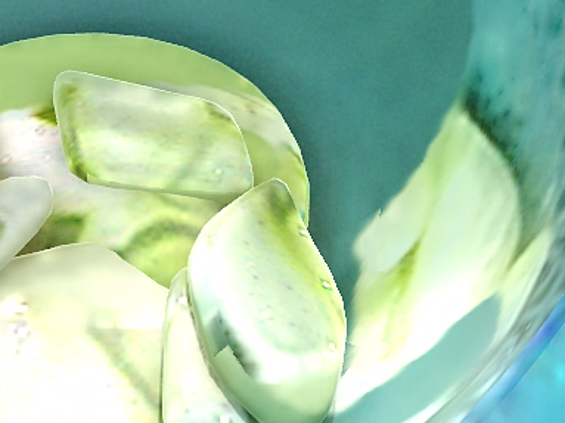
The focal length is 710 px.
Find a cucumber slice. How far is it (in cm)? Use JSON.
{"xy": [93, 136], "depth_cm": 19.6}
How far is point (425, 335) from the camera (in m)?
0.16
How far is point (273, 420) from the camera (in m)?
0.14
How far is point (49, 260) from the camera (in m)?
0.17
